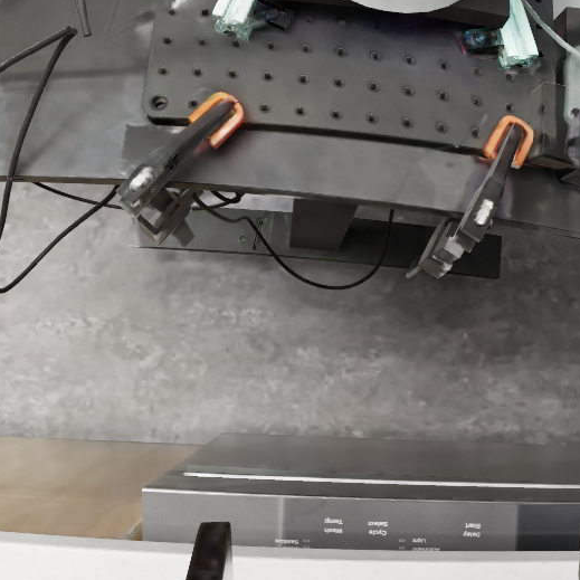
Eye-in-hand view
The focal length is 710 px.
depth at the point at (67, 504) ... 56.1 cm
farther from camera (the point at (417, 103) vs the point at (405, 340)) ... the point at (405, 340)
the point at (49, 349) camera distance ... 128.5 cm
dist the point at (454, 297) to the point at (405, 340) ... 12.4 cm
sensor-to-point at (15, 554) distance ... 39.4 cm
